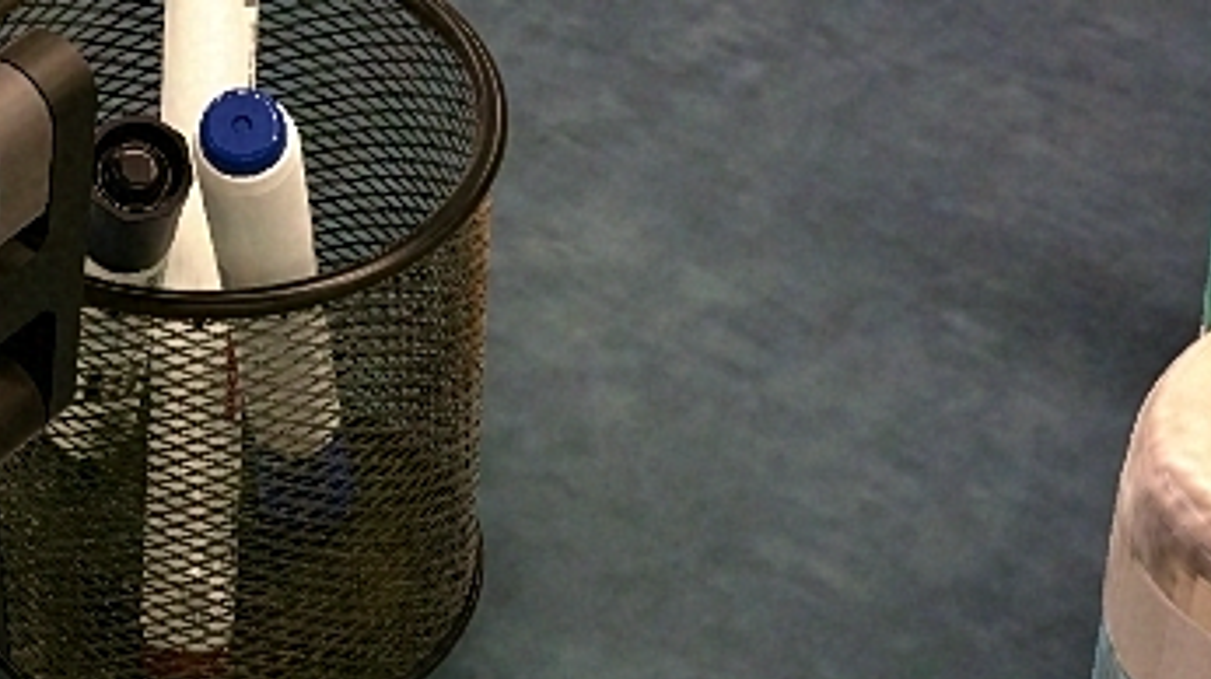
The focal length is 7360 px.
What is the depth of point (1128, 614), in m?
1.08
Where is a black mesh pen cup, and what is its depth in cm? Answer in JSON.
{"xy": [40, 586], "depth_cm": 113.8}
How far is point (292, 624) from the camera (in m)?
1.13
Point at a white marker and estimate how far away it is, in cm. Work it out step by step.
Pixel: (253, 176)
Edge pixels: (199, 194), (304, 179)
Apparent span = √((304 − 199)² + (194 − 179)²) = 106 px
Actual span ≈ 1.5 cm
Depth = focal length × actual span ÷ apparent span = 7360 × 1.5 ÷ 106 = 104.2 cm
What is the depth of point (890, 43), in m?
1.26
